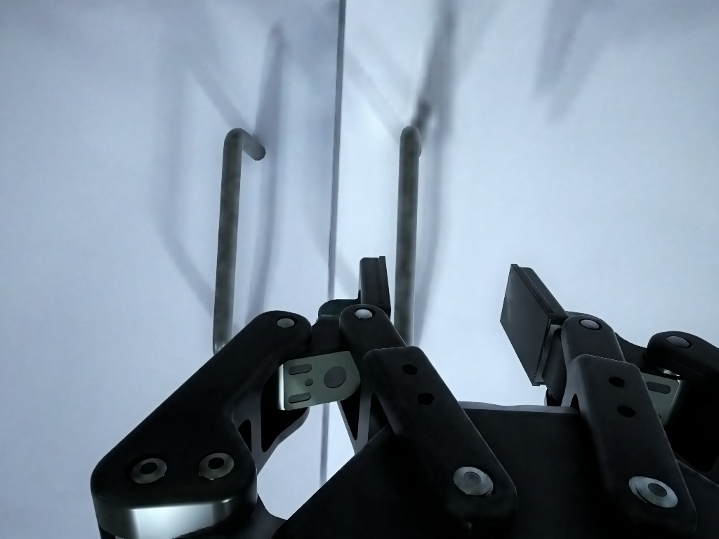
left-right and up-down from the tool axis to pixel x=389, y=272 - left: 1.5 cm; down: 2.0 cm
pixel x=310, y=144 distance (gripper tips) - 10.9 cm
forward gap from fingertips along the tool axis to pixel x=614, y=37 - 9.2 cm
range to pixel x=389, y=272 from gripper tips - 6.1 cm
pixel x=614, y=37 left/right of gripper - right
